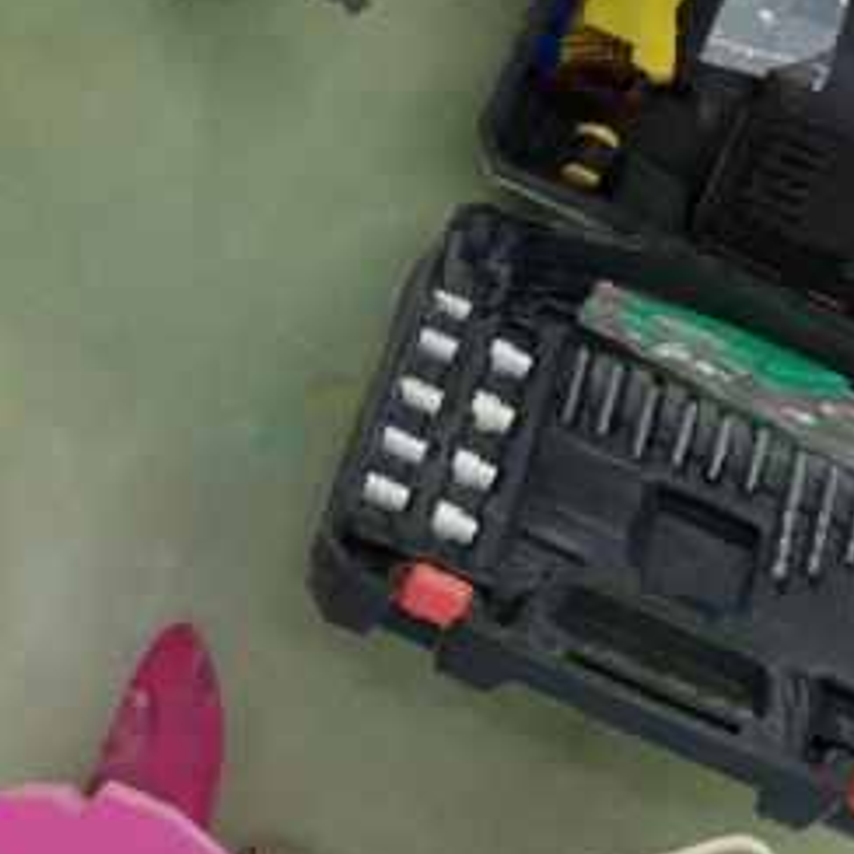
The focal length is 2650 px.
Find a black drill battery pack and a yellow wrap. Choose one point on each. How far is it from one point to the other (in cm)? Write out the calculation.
Black drill battery pack: pixel (799, 232), depth ≈ 121.3 cm
Yellow wrap: pixel (600, 61), depth ≈ 124.7 cm
Gap in the image plane ≈ 11.7 cm
Depth gap = 124.7 - 121.3 = 3.4 cm
Distance = √(gap in the image plane² + depth gap²) = √(11.7² + 3.4²) = 12.2 cm
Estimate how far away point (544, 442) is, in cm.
115.1
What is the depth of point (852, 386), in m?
1.22
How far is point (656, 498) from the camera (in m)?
1.15
